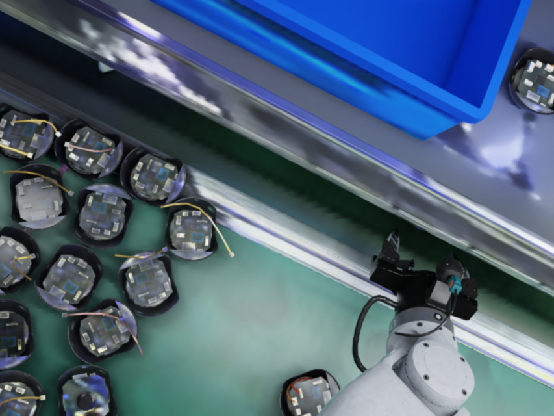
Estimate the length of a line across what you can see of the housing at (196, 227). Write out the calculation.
True size ≈ 8.2 cm
Opposite edges: (193, 197), (200, 260)
Apparent size = √((200 − 193)² + (260 − 197)²) = 63 px
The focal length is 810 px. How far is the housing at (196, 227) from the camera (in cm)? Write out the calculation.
Distance from the camera = focal length × true size ÷ apparent size = 810 × 8.2 ÷ 63 = 105.4 cm
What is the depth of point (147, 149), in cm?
105.4
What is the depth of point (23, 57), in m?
1.038
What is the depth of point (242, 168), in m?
1.095
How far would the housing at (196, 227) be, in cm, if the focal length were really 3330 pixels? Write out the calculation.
Distance from the camera = focal length × true size ÷ apparent size = 3330 × 8.2 ÷ 63 = 433.4 cm
